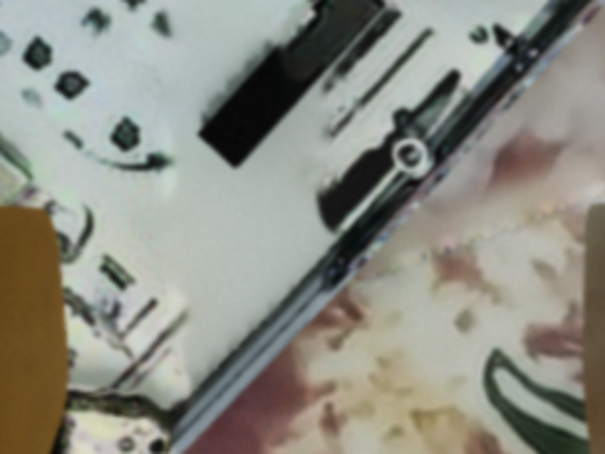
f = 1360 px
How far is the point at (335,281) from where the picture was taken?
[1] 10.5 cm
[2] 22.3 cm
2

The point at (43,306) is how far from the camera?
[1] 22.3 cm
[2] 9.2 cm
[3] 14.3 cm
2

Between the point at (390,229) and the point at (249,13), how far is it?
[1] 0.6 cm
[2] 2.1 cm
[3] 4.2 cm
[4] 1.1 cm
3

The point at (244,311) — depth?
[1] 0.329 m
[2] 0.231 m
2

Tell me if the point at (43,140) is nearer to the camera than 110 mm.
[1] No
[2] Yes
1

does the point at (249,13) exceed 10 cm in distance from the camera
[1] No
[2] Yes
2

